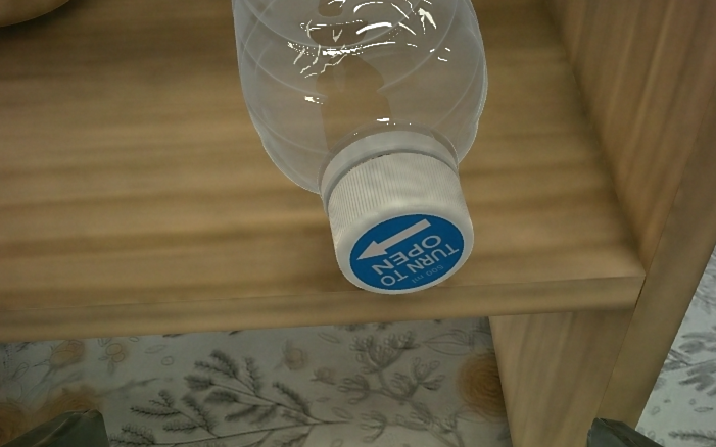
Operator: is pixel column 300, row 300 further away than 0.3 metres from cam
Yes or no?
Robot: no
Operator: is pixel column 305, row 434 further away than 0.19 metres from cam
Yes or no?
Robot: yes
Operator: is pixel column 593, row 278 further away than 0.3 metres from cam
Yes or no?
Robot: no
